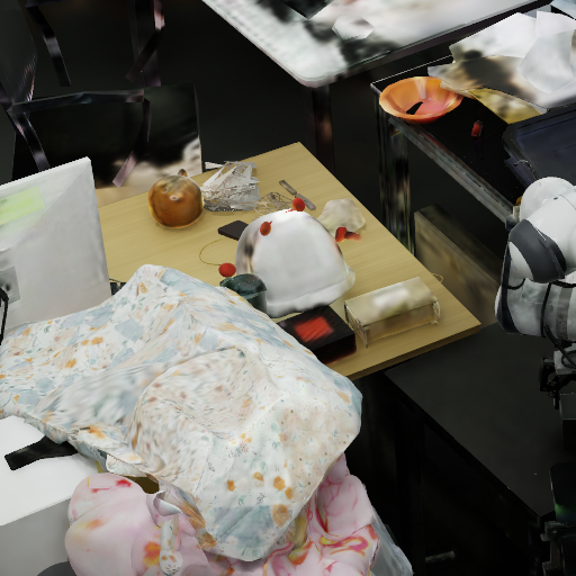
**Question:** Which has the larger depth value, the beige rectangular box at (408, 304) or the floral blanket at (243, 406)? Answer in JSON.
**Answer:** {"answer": "beige rectangular box"}

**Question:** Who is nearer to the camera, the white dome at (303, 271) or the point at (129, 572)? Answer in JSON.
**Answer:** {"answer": "point at (129, 572)"}

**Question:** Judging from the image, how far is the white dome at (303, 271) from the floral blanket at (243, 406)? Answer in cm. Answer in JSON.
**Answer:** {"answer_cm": 85}

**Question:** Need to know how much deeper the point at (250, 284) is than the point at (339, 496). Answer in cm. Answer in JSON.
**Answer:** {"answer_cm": 62}

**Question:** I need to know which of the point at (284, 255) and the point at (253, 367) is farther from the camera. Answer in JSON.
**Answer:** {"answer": "point at (284, 255)"}

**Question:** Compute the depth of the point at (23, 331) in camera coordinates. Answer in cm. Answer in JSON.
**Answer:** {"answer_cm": 393}

